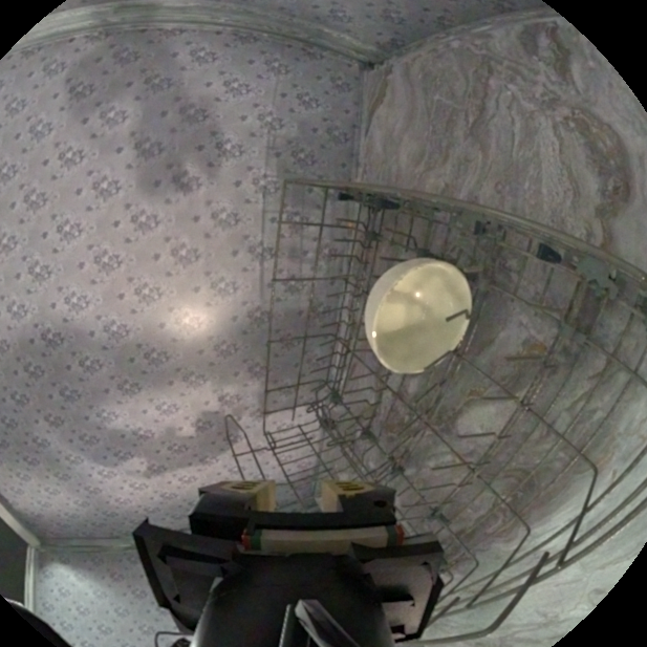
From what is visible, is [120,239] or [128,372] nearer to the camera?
[120,239]

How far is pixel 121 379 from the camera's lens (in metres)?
0.40

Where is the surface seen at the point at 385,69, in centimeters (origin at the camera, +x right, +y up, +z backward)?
(11.6, 43.4, -33.1)

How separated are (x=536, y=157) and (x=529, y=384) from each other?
0.784 feet

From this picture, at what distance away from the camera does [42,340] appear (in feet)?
0.97

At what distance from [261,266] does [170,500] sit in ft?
2.07

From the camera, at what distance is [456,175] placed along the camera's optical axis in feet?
0.94

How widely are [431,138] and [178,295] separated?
1.472ft

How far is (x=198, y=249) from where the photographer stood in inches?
15.72

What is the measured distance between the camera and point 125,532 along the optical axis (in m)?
0.50

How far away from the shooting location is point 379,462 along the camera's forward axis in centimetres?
48.1

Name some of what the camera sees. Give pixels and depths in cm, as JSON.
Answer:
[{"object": "metal wire dish rack", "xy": [480, 223], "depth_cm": 16.8}]

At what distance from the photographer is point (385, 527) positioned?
0.07 metres

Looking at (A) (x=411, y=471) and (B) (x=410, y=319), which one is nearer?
(B) (x=410, y=319)

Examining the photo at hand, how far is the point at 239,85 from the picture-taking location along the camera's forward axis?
1.049 feet

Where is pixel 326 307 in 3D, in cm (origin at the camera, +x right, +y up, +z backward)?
(0.6, 3.2, -56.1)

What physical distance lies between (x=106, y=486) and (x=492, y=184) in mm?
906
